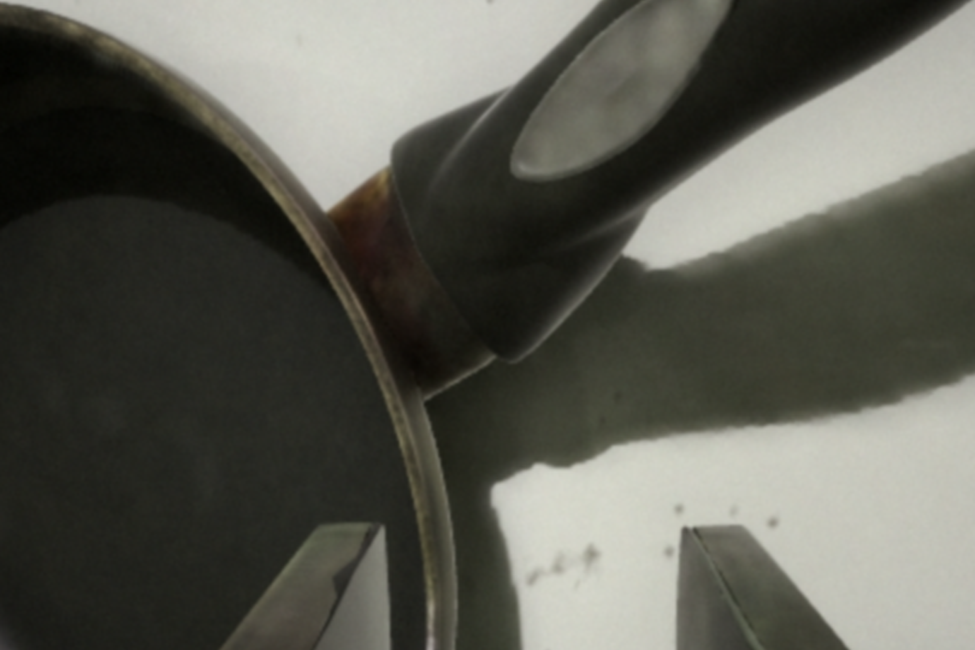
[request] How far the fingers are from point (34, 107)? (Unit: mm)
[reply] It's 174mm.
[request] lateral/vertical alignment correction for point (740, 66)
(Unit: mm)
[reply] Go 23mm to the right and 56mm up.
[request] In gripper coordinates, how is point (396, 268) offset from the fingertips? (Unit: mm)
[reply] 20mm to the left, 33mm up and 58mm forward in the gripper frame.
[request] How far forward must the end effector still travel before its fingertips draw level with point (740, 66)? (Unit: mm)
[reply] 14mm ahead.
